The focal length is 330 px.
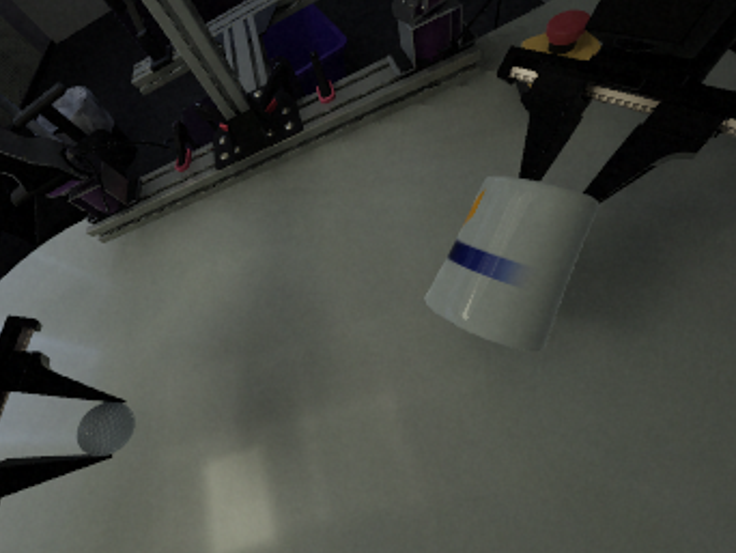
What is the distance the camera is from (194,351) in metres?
0.422

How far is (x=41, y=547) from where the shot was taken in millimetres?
353

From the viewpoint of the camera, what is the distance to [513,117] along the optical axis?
474mm

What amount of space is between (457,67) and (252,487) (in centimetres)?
60.0

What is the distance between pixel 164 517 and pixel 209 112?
1.887ft

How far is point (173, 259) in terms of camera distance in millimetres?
499

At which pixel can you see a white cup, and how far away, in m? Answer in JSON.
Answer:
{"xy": [513, 222], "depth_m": 0.215}

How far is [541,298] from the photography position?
0.723ft

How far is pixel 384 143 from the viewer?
19.85 inches

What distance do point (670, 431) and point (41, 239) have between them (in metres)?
1.649

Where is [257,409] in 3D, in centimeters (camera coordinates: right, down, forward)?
(-13.8, 15.7, 37.6)

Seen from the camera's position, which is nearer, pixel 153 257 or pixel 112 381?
pixel 112 381

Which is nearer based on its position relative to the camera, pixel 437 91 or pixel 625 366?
pixel 625 366

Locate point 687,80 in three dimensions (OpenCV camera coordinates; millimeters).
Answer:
(168, -108, 209)

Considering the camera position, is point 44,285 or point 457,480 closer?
point 457,480

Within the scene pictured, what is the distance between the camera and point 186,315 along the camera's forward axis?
17.68 inches

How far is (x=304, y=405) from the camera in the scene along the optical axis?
36.9 centimetres

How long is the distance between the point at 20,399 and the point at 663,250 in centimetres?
87.3

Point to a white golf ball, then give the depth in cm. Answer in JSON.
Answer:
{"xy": [100, 437], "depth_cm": 23.7}
